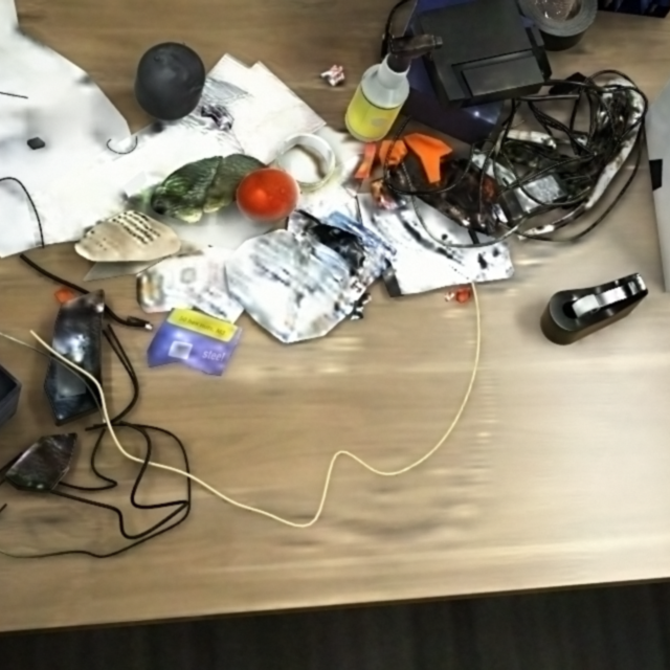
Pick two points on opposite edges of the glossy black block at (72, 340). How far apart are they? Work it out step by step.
Real size ~ 6.4 cm
Edge pixels: (52, 340), (101, 340)
Size in pixels = 101 - 52 = 49 px
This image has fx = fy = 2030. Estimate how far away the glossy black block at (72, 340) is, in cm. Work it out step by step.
Distance = focal length * real size / size in pixels = 2030 * 6.4 / 49 = 265.1 cm
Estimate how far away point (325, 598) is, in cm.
270.1
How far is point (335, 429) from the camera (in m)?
2.792
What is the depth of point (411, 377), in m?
2.850
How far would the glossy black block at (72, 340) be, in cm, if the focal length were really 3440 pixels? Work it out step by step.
Distance = focal length * real size / size in pixels = 3440 * 6.4 / 49 = 449.3 cm
